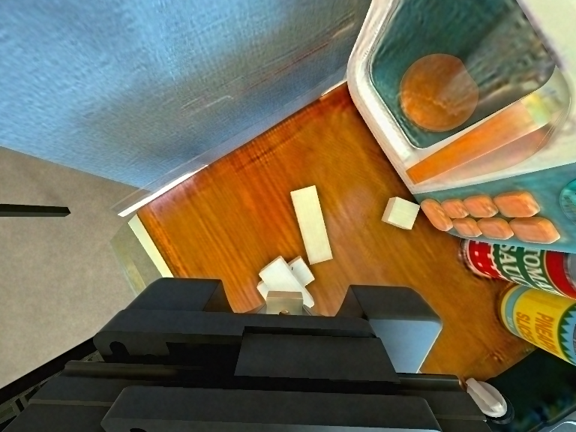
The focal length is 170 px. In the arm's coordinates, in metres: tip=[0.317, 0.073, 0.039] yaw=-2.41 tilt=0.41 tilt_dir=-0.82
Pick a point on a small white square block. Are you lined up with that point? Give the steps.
Small white square block: pixel (401, 214)
Going straight down, the gripper lands at: (284, 291)
Offset right in the picture: about 0.130 m
Offset up in the picture: about 0.086 m
Picture right, in the arm's axes = (cos(yaw), sin(yaw)) = (cos(-2.41), sin(-2.41)) = (-0.744, -0.668)
Picture up, in the arm's axes = (-sin(yaw), cos(yaw)) = (0.668, -0.744)
Move = offset right * picture right + offset up * picture up = 0.130 * (-0.744, -0.668) + 0.086 * (0.668, -0.744) = (-0.039, -0.151) m
Target = tip + move = (0.317, 0.073) + (-0.039, -0.151) = (0.278, -0.078) m
Distance to move = sqrt((-0.039)^2 + (-0.151)^2) = 0.156 m
Lined up (within 0.02 m)? 0.156 >= 0.02, so no
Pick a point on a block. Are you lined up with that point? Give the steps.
Block: pixel (300, 264)
Going straight down, the gripper lands at: (284, 291)
Offset right in the picture: about 0.017 m
Offset up in the picture: about 0.025 m
Picture right, in the arm's axes = (cos(yaw), sin(yaw)) = (cos(-2.41), sin(-2.41)) = (-0.744, -0.668)
Picture up, in the arm's axes = (-sin(yaw), cos(yaw)) = (0.668, -0.744)
Move = offset right * picture right + offset up * picture up = 0.017 * (-0.744, -0.668) + 0.025 * (0.668, -0.744) = (0.004, -0.030) m
Target = tip + move = (0.317, 0.073) + (0.004, -0.030) = (0.321, 0.043) m
Distance to move = sqrt(0.004^2 + (-0.030)^2) = 0.030 m
Lined up (within 0.02 m)? 0.030 >= 0.02, so no
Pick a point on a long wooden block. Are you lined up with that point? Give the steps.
Long wooden block: pixel (307, 224)
Going straight down, the gripper lands at: (284, 291)
Offset right in the picture: about 0.025 m
Offset up in the picture: about 0.071 m
Picture right, in the arm's axes = (cos(yaw), sin(yaw)) = (cos(-2.41), sin(-2.41)) = (-0.744, -0.668)
Picture up, in the arm's axes = (-sin(yaw), cos(yaw)) = (0.668, -0.744)
Move = offset right * picture right + offset up * picture up = 0.025 * (-0.744, -0.668) + 0.071 * (0.668, -0.744) = (0.029, -0.070) m
Target = tip + move = (0.317, 0.073) + (0.029, -0.070) = (0.346, 0.003) m
Distance to move = sqrt(0.029^2 + (-0.070)^2) = 0.076 m
Lined up (within 0.02 m)? 0.076 >= 0.02, so no
